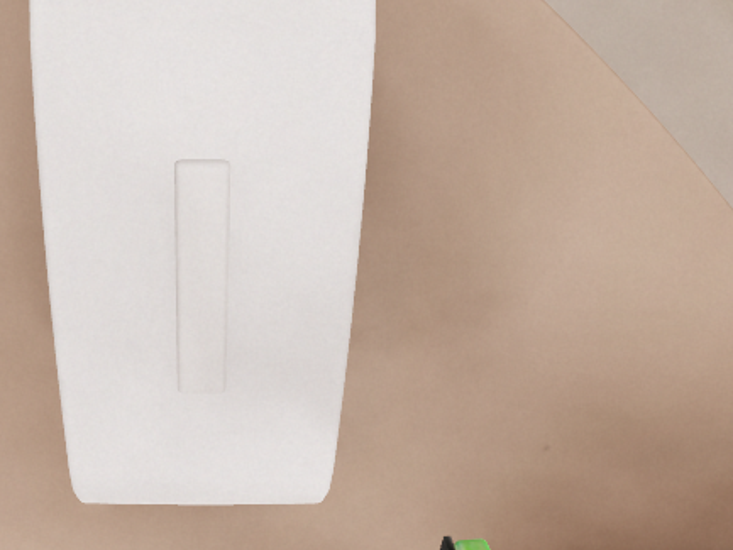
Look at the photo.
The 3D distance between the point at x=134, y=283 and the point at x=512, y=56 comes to 12.5 centimeters.
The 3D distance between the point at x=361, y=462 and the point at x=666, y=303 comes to 11.9 centimeters.
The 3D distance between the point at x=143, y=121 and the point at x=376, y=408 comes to 15.0 centimeters.
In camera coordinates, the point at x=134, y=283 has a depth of 14.2 centimeters.
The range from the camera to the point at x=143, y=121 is 12.9 centimeters.
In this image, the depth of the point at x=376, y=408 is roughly 25.4 centimeters.
